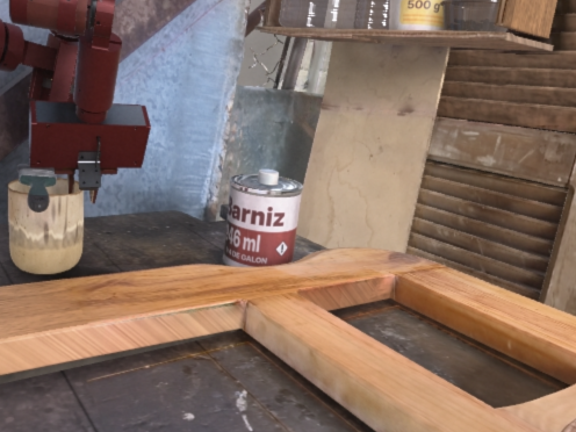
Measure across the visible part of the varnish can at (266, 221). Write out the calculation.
Real size ≈ 10.4 cm
Endpoints: (226, 218), (297, 225)
Size in the image = √((297 - 226)² + (225 - 218)²) = 71 px
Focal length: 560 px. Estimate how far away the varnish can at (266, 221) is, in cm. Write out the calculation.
Distance = focal length · real size / size in the image = 560 · 10.4 / 71 = 82.0 cm
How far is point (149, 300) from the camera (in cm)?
59.8
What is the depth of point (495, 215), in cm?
98.1
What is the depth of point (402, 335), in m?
0.67
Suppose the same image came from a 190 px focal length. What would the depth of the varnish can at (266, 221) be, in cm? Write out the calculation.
Distance = focal length · real size / size in the image = 190 · 10.4 / 71 = 27.8 cm
